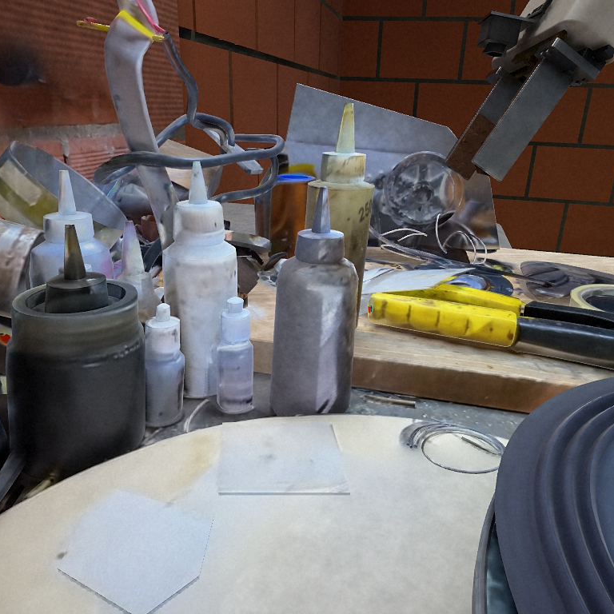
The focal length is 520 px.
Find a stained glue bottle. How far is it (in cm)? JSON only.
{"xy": [321, 383], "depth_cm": 30.2}
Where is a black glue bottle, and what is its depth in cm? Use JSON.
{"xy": [75, 336], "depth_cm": 24.1}
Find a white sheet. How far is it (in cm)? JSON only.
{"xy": [116, 529], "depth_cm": 21.6}
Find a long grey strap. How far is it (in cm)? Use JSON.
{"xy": [124, 87], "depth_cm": 31.4}
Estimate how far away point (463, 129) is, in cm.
197.3
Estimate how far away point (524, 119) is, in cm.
36.7
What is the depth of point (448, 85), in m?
1.932
